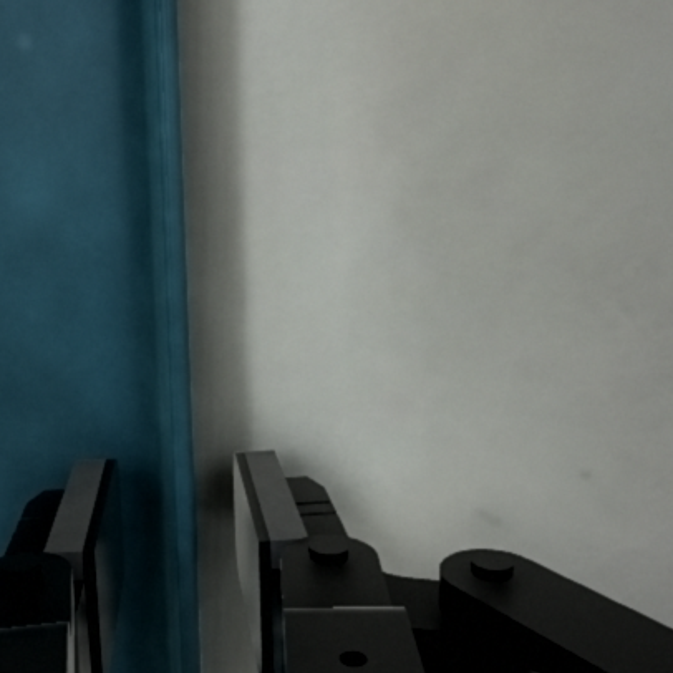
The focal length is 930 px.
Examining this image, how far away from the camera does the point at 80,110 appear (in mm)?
145

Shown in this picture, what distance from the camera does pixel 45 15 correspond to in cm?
14.2

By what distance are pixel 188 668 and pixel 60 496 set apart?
3.5cm

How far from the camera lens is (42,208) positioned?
149 mm

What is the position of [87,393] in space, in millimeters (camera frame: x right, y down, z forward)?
(-43, 10, 157)

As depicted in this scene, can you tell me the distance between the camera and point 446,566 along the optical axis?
0.374ft

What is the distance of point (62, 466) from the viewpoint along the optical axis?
160 mm

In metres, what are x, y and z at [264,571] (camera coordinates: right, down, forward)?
(-0.010, 0.031, 0.123)

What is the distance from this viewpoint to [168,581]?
158 mm

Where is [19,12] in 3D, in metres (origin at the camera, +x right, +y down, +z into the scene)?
(-0.051, -0.052, 0.142)

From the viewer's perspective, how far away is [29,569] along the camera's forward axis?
0.107 metres

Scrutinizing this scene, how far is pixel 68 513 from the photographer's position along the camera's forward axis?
129 mm

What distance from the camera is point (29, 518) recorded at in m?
0.137
